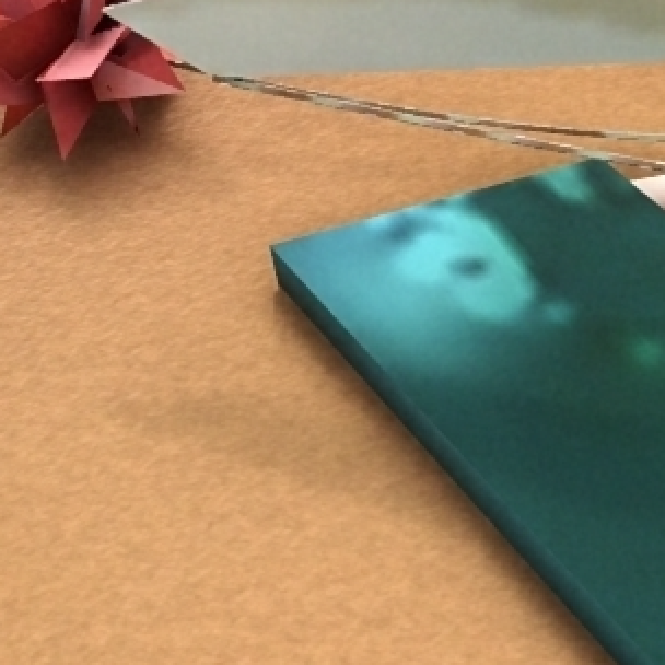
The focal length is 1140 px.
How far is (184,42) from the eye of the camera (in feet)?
0.56

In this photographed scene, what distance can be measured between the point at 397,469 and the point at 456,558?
0.059 ft

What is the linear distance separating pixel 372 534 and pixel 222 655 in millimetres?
27

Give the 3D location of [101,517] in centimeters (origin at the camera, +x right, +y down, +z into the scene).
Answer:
(-3.5, 2.8, 17.9)

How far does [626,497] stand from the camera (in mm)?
157

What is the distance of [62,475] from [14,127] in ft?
0.32

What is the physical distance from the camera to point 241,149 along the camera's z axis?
9.24 inches

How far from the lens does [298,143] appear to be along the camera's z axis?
0.23 metres

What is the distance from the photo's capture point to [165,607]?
16.7 cm

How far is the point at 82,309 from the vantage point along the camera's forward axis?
209 millimetres

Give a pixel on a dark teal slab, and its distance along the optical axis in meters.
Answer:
[515, 390], 0.172 meters

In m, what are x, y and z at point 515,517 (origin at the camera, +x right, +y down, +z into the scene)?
(0.025, 0.026, 0.159)

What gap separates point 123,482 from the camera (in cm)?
18.2

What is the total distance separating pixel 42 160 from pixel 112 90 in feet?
0.08

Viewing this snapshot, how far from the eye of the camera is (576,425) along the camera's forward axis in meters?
0.17

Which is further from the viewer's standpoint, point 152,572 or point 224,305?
point 224,305
